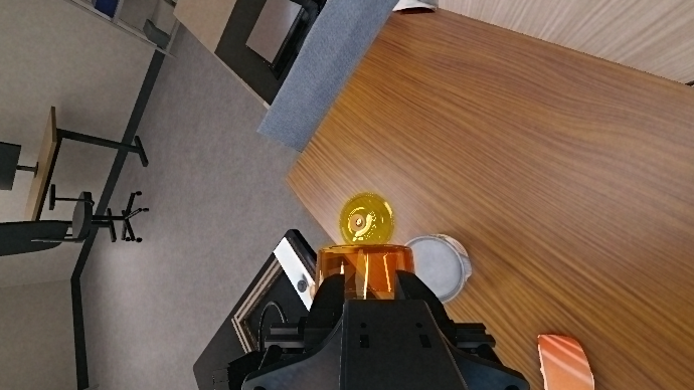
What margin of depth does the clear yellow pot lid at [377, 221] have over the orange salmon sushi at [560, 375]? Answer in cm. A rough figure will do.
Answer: 12
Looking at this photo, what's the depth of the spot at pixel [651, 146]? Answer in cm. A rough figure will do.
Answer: 18
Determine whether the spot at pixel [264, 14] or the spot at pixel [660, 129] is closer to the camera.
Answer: spot at pixel [660, 129]
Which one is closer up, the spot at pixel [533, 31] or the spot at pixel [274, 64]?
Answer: spot at pixel [533, 31]
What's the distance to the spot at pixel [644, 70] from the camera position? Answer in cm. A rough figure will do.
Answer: 19
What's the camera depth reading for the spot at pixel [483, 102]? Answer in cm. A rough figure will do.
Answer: 26
